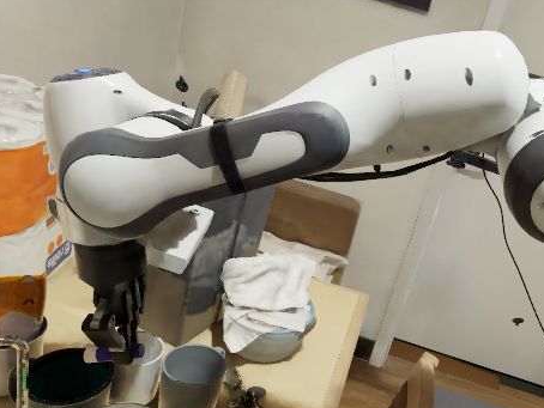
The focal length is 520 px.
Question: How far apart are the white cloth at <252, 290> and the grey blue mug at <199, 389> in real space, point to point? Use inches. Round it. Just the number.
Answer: 9

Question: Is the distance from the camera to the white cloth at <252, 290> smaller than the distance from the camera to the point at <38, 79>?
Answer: yes

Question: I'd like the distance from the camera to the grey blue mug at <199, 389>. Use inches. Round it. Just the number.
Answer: 30

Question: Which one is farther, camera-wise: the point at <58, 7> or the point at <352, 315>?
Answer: point at <58, 7>

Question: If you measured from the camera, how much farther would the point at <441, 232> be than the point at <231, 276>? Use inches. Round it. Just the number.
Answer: 45

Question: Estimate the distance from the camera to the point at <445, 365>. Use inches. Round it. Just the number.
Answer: 87

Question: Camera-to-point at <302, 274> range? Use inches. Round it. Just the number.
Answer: 40

